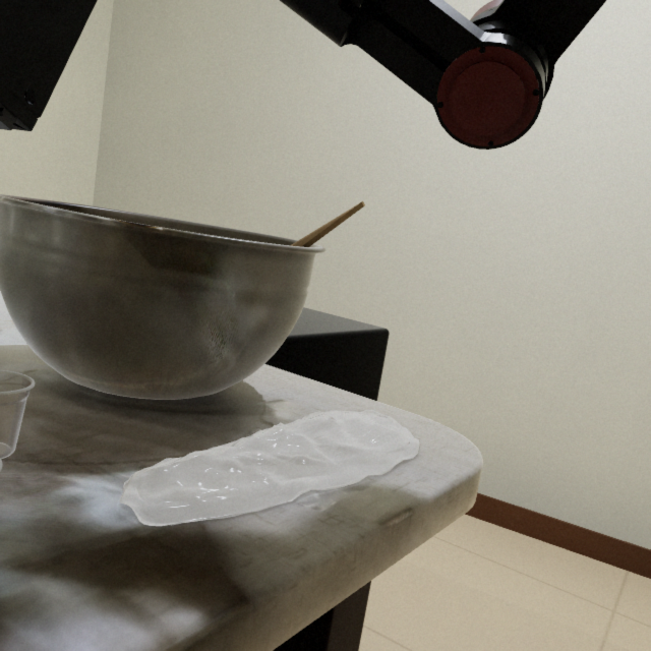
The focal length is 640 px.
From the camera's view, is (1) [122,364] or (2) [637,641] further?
(2) [637,641]

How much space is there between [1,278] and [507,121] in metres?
0.347

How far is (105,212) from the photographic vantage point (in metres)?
0.597

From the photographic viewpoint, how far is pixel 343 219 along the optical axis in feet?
1.632

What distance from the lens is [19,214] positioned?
16.20 inches

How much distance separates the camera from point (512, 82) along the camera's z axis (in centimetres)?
36.0

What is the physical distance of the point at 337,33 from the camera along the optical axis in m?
0.361

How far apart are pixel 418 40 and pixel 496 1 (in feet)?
0.334

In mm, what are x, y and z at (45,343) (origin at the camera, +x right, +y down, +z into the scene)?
(-190, 12, 432)

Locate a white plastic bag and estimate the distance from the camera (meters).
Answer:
[230, 479], 0.334 meters

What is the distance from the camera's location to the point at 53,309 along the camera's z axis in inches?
16.14

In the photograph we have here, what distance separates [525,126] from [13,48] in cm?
27.1

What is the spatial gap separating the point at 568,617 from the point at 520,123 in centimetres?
175.5

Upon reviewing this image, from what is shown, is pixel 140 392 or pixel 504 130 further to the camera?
pixel 140 392

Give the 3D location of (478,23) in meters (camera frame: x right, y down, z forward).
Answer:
(0.094, -0.185, 0.391)

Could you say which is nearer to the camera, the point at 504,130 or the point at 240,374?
the point at 504,130

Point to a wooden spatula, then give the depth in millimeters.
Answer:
[334, 224], 498 millimeters

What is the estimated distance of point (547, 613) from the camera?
1762 mm

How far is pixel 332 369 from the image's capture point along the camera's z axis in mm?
1056

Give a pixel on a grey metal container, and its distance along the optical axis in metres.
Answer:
(199,315), 0.415 metres
